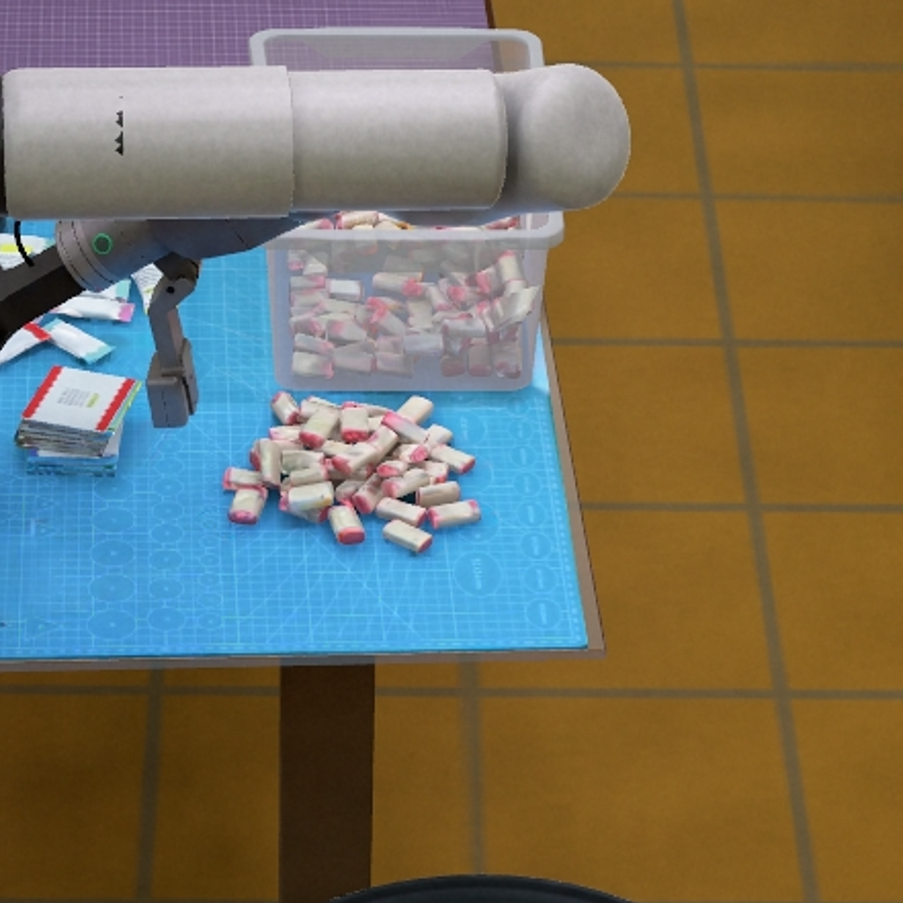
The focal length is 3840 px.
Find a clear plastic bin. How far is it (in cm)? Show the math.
Position in the image: (328, 314)
Endpoints: (270, 308), (542, 300)
Size in the image = √((542 - 270)² + (308 - 300)²) = 272 px
True size ≈ 20.0 cm
Depth = focal length · true size / size in the image = 3840 · 20.0 / 272 = 282.4 cm
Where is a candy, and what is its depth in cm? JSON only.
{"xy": [248, 500], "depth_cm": 273.1}
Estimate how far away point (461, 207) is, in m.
2.29
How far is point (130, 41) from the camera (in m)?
3.31
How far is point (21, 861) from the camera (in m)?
3.63
